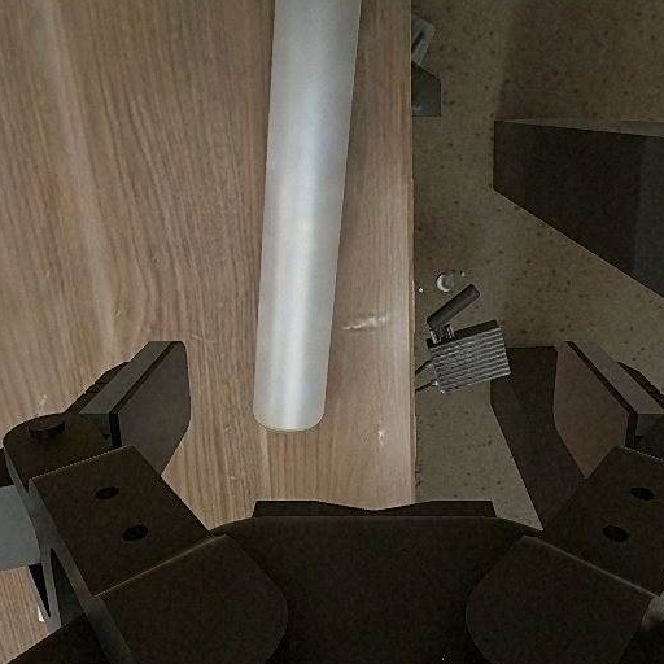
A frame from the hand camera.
Is pixel (589,7) further away from the camera than pixel (564,407)?
yes
Could you tell me how far apart pixel (531,25) and pixel (426,38) really are?
about 211 mm
Let me know the depth of pixel (426,38).
about 1088 mm
Tell me how far into the scene pixel (531,25) sits, measured from the camera.
about 1090 mm
Depth reading at pixel (489,285)?
about 1285 mm
So how far away from us is pixel (361,44) in this picture?
about 342 mm
Measure the straight-line distance from pixel (589,7) to pixel (489,285).
about 588 mm
Distance of pixel (563,25) from the lens?
about 1086 mm
